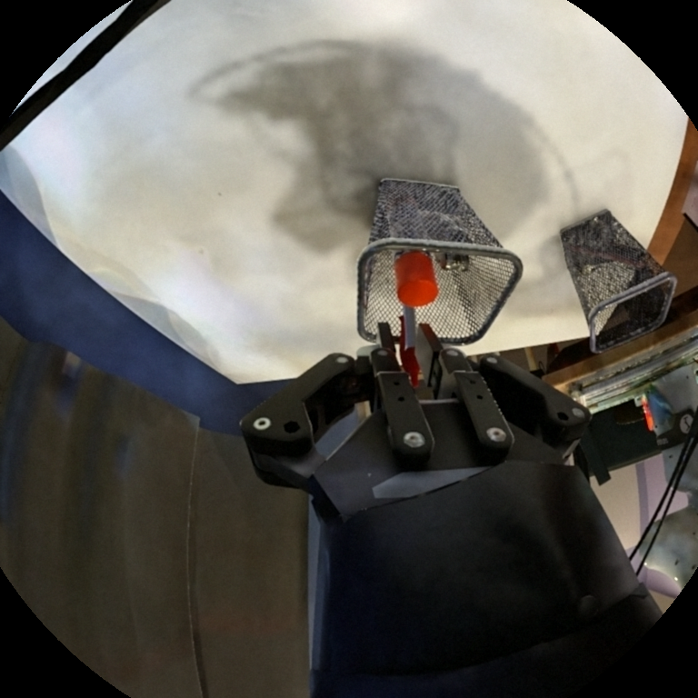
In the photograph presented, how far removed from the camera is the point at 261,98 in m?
0.140

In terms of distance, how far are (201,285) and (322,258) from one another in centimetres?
16.3

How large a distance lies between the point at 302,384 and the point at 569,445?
106mm

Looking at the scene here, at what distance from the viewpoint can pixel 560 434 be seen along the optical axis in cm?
7.9

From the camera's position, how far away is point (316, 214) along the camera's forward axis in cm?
23.6

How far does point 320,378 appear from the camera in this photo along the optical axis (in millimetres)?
109

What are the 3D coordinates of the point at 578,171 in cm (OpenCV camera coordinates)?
(20.5, -15.9, 15.8)

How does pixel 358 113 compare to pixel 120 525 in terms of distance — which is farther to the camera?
pixel 120 525

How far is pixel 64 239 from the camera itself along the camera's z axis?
0.218 metres

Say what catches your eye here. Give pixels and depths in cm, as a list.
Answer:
- grey mesh organiser (603,214): 18.5 cm

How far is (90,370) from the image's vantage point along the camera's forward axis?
21.6cm

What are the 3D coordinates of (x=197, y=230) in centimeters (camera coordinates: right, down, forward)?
(-15.5, -12.2, 24.5)

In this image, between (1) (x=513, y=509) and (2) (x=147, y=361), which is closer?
(1) (x=513, y=509)

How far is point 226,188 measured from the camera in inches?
8.14

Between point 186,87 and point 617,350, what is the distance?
0.735 meters

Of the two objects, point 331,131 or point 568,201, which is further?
point 568,201

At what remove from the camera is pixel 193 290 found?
0.327 m

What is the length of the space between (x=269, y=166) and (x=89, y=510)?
367 mm
